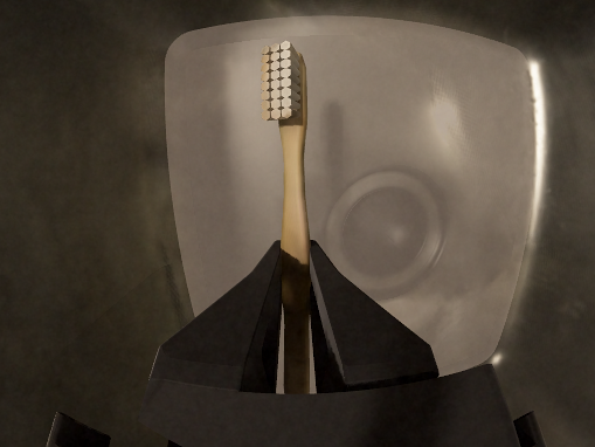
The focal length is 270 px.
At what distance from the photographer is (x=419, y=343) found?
0.046m

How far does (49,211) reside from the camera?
0.070 metres

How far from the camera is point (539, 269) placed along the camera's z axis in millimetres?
156

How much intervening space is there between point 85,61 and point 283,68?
9.3 cm

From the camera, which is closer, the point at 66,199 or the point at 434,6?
the point at 66,199

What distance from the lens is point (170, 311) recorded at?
155 millimetres

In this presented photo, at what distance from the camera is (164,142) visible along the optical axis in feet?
0.456

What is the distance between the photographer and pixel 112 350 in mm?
98

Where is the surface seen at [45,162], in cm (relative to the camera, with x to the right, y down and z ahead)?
(-9.5, -2.2, 6.6)

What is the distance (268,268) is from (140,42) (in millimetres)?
146

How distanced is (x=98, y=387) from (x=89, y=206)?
3.33 inches

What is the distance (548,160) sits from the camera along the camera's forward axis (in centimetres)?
13.8

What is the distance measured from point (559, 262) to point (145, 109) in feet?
1.017

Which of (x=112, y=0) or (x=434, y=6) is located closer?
(x=112, y=0)

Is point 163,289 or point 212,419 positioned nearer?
point 212,419

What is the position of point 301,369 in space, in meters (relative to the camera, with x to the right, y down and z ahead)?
(0.002, 0.070, 0.114)

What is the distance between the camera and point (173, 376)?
0.129ft
